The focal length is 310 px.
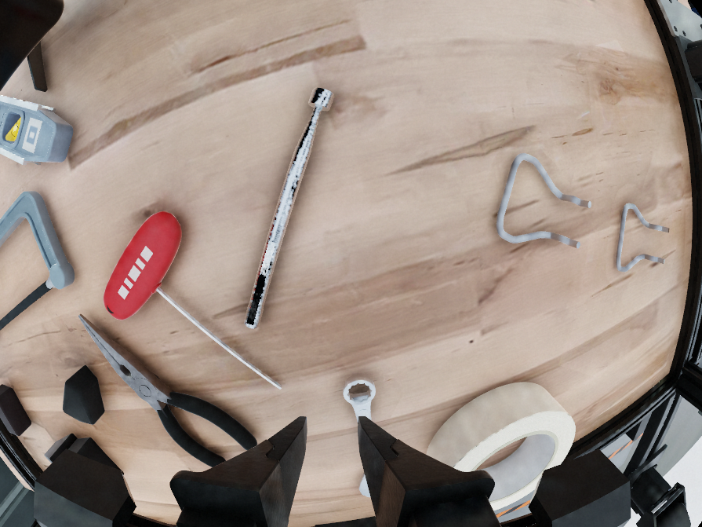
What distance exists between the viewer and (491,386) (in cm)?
19.1

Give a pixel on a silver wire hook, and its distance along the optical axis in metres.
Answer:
(624, 211), 0.165 metres

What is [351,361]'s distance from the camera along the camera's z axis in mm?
177

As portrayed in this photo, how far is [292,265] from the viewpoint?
16.1cm

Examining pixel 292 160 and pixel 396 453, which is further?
pixel 292 160

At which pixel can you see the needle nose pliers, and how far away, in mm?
(152, 389), 161 mm

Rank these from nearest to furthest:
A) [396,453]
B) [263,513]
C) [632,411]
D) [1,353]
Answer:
1. [263,513]
2. [396,453]
3. [1,353]
4. [632,411]

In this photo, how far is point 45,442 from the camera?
0.612 ft

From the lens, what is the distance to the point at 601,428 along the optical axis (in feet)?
0.720

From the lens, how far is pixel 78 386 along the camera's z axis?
14.6cm

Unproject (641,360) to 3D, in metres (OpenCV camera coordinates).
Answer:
(0.307, 0.097, 0.209)

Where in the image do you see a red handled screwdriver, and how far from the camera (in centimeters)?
(138,272), 14.0 centimeters

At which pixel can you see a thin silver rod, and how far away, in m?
[270, 255], 0.147 m

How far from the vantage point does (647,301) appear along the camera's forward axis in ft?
0.630

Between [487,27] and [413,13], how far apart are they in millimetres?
47

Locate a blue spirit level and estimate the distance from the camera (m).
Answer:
(32, 133), 0.110 m

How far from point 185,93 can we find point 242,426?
210mm

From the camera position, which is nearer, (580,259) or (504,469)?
(580,259)

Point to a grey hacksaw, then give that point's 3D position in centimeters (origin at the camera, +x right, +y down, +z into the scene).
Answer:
(43,235), at (-20.6, -2.1, 13.3)

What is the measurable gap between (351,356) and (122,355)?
15.1 cm

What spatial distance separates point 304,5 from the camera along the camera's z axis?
0.419 ft

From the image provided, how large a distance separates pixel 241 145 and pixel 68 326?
19.0 cm

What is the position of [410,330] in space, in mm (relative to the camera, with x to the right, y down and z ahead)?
(35, 39, 175)
